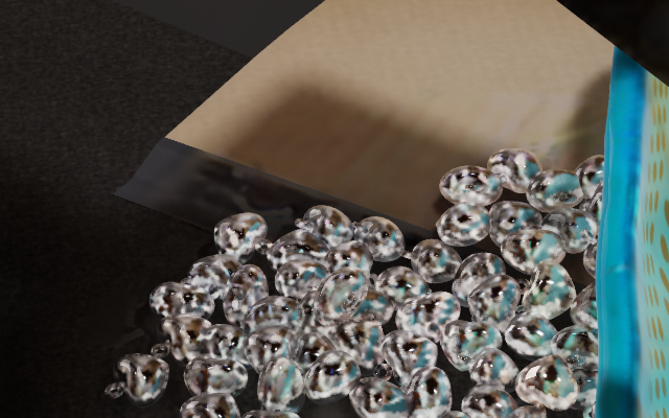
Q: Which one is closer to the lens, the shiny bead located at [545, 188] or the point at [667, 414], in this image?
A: The point at [667, 414]
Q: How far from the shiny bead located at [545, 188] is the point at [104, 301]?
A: 0.130 m
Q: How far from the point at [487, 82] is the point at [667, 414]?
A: 0.195 m
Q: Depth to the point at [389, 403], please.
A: 0.569 m
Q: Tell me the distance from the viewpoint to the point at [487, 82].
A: 0.683 m
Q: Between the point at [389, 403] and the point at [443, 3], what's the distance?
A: 0.191 m
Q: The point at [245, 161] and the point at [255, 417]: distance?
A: 0.117 m
